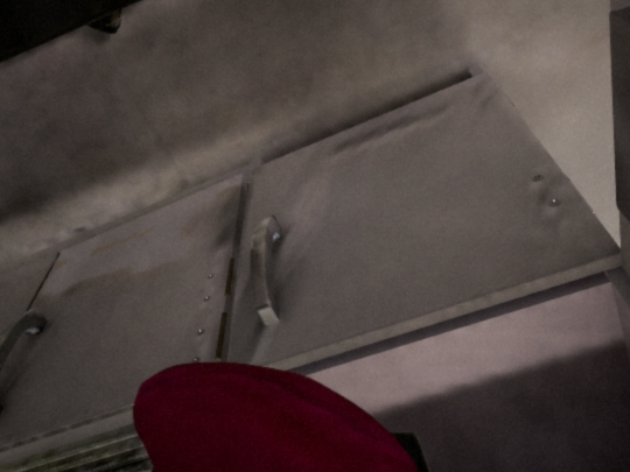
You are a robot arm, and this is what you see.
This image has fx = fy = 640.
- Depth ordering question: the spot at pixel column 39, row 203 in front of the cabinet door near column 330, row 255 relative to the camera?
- no
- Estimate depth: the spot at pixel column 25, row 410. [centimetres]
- About 48.5 centimetres.
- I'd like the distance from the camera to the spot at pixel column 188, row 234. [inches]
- It's 24.0 inches away.
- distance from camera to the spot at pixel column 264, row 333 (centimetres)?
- 43.7 centimetres or so.
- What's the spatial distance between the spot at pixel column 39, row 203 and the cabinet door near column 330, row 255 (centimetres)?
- 42.3 centimetres or so.
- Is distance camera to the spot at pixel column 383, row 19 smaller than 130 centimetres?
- yes
